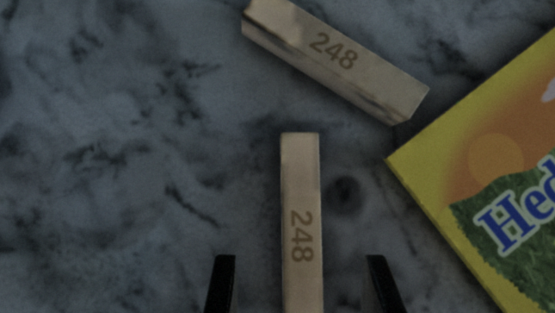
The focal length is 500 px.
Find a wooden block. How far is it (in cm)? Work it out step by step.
Pixel: (293, 220)
Edges: (281, 239), (321, 238)
Span in pixels = sqrt((321 - 281)^2 + (239 - 238)^2) = 40 px
Actual span ≈ 1.5 cm
Distance = focal length * actual span / span in pixels = 500 * 1.5 / 40 = 18.8 cm
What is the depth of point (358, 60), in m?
0.19
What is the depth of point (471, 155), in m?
0.20
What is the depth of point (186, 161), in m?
0.21
